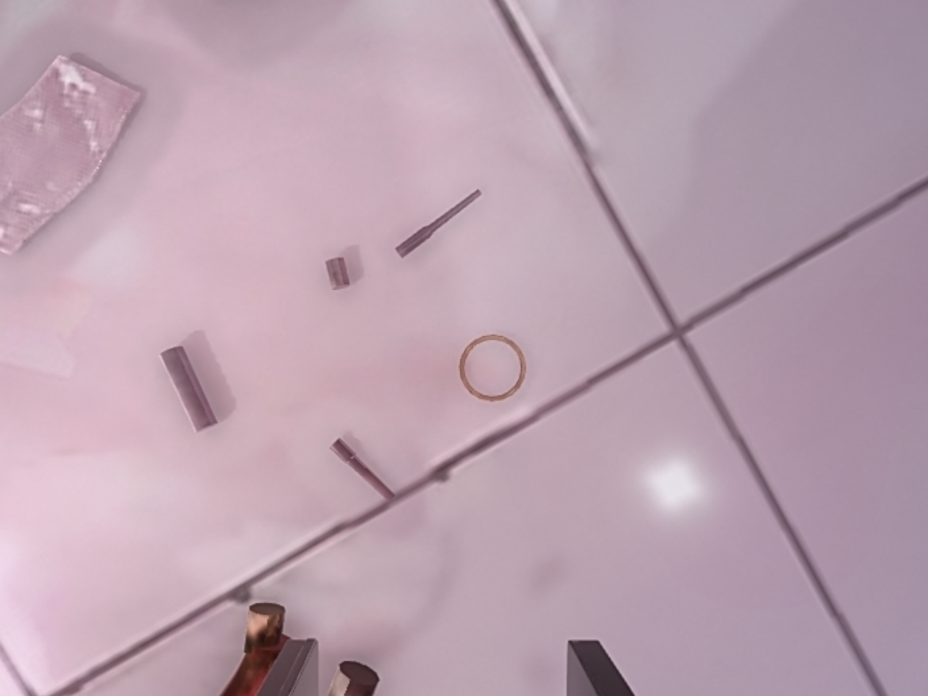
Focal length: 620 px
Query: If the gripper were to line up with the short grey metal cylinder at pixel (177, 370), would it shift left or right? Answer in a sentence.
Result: Horizontally, the short grey metal cylinder at pixel (177, 370) is offset from the gripper to the left.
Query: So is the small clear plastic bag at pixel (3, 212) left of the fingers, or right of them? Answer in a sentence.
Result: The lateral correction needed for the small clear plastic bag at pixel (3, 212) is to the left.
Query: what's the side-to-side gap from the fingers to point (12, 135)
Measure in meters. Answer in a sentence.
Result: The lateral move that lines the hand up with point (12, 135) is 0.160 m left.
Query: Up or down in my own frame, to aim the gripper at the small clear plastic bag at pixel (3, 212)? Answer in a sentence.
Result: For pointing at the small clear plastic bag at pixel (3, 212), the required vertical shift in gripper coordinates is up.
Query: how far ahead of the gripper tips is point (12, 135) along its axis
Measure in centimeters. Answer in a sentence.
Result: Depth-wise, along the approach, point (12, 135) lies in front of the fingers by 9.7 cm.
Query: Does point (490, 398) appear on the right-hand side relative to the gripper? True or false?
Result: true
